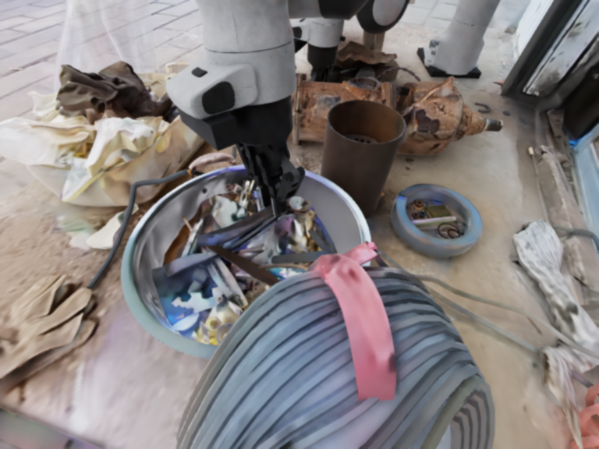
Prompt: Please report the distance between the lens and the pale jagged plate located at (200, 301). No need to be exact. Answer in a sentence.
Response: The image puts the pale jagged plate located at (200, 301) at a depth of 38 cm.

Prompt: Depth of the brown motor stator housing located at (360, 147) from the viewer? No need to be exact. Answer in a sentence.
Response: The brown motor stator housing located at (360, 147) sits 42 cm from the camera.

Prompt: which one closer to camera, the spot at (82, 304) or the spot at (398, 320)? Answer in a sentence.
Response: Looking at the spot at (82, 304) and the spot at (398, 320), the camera sits closer to the spot at (398, 320).

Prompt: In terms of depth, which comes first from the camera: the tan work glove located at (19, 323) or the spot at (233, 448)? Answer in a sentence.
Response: From the camera's viewpoint, the closer of the tan work glove located at (19, 323) and the spot at (233, 448) is the spot at (233, 448).

